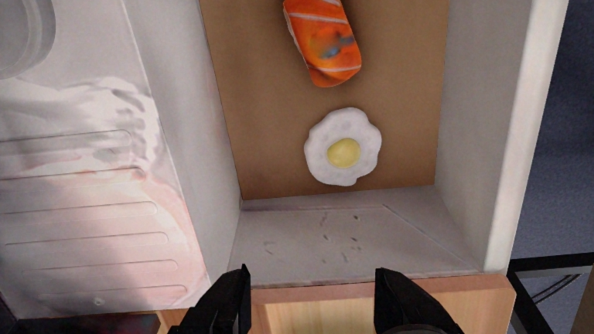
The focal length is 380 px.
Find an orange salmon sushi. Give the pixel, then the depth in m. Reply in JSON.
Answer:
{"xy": [322, 59], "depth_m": 0.219}

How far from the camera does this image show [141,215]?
180mm

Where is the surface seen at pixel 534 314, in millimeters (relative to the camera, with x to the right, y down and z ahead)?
(353, 219, 572)

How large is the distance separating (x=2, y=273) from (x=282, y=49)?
0.651ft

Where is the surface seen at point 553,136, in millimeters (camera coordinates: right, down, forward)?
(493, -59, 739)

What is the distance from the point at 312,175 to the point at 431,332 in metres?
0.186

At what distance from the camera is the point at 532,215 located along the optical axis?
83.4 cm

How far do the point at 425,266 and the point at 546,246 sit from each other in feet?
2.726

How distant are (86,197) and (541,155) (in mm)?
823

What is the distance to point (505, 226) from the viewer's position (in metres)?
0.196

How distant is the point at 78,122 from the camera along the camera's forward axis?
0.158 m

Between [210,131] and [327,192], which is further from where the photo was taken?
[327,192]

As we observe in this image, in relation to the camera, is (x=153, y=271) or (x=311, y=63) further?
(x=311, y=63)

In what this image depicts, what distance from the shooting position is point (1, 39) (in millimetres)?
120

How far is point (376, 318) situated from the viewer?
0.521 ft

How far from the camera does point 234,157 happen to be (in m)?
0.279

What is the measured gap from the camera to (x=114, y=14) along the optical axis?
0.136 metres

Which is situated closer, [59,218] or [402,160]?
[59,218]
